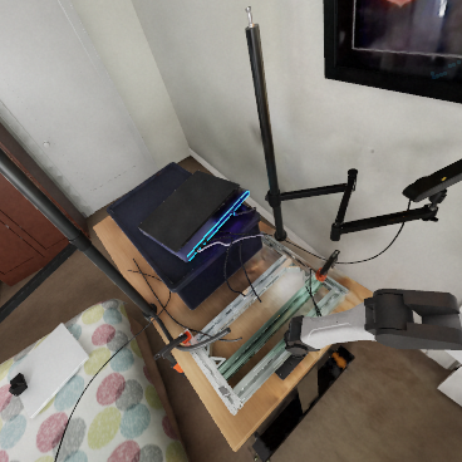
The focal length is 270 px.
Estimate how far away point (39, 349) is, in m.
1.451
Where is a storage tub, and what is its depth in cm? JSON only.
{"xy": [211, 278], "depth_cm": 94.6}
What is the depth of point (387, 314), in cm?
50.1
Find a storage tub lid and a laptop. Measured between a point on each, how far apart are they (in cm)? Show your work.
Storage tub lid: at (165, 185), depth ≈ 124.7 cm
Laptop: at (204, 214), depth ≈ 98.2 cm
Offset in the image plane ≈ 21.3 cm
Depth offset = 124.7 - 98.2 = 26.5 cm
Distance = sqrt(offset in the image plane^2 + depth offset^2) = sqrt(21.3^2 + 26.5^2) = 34.0 cm
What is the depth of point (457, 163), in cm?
60.4
